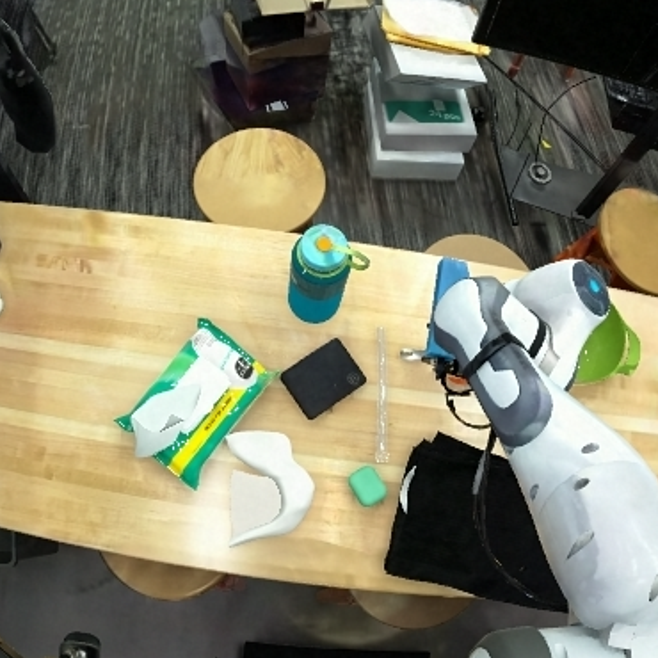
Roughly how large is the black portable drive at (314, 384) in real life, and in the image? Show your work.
True size: about 11.9 cm
Endpoints: (293, 398), (352, 359)
Size in pixels = sqrt((352 - 293)^2 + (398 - 359)^2) = 71 px
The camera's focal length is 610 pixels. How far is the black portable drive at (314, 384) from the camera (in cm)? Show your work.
Distance = focal length * true size / size in pixels = 610 * 11.9 / 71 = 102.2 cm
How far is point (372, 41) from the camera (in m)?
2.144
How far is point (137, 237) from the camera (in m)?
1.077
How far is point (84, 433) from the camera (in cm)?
96.1
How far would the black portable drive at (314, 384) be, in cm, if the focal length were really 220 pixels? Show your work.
Distance = focal length * true size / size in pixels = 220 * 11.9 / 71 = 36.9 cm
